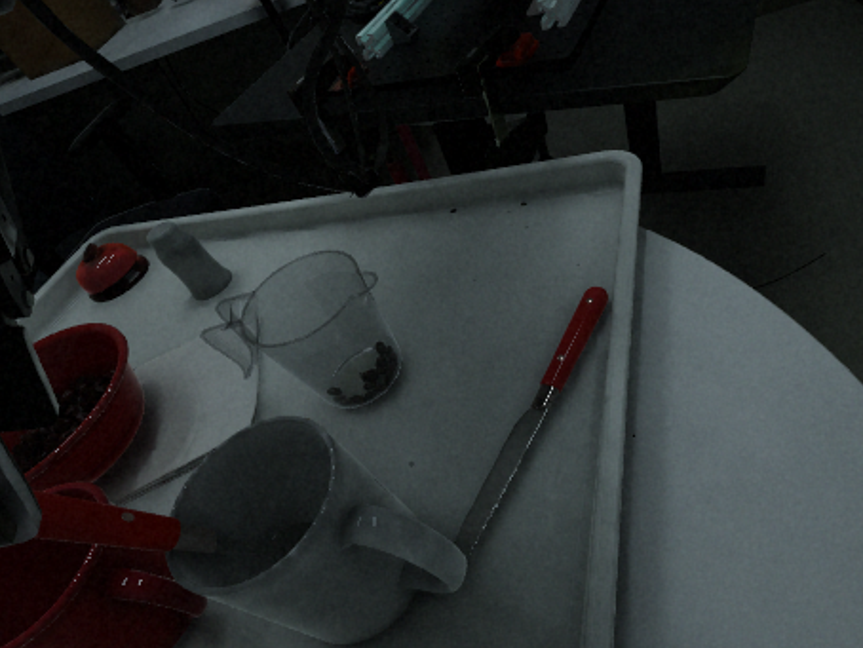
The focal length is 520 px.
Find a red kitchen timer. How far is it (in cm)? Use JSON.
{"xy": [111, 263], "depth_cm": 55.8}
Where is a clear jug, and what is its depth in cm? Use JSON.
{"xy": [339, 352], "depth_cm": 31.4}
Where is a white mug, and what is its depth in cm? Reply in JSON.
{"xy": [310, 590], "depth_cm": 21.6}
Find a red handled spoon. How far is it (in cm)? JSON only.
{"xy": [97, 525], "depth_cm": 19.3}
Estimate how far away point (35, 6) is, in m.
0.163
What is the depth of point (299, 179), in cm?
25.0
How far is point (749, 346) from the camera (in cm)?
31.7
